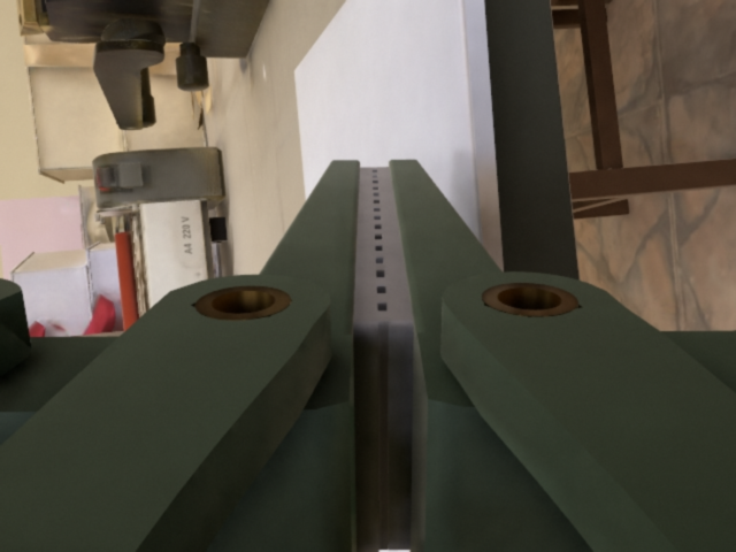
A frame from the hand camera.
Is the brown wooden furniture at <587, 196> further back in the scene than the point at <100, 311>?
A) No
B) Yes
B)
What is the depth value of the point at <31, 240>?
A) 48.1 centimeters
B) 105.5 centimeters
B)
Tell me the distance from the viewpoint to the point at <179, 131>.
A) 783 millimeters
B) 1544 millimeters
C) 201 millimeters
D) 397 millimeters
A)
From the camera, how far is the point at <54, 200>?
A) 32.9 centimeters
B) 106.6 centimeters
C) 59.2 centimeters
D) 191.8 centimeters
B)
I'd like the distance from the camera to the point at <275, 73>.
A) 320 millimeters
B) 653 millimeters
A)
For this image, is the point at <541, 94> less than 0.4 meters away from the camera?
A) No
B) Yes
B)
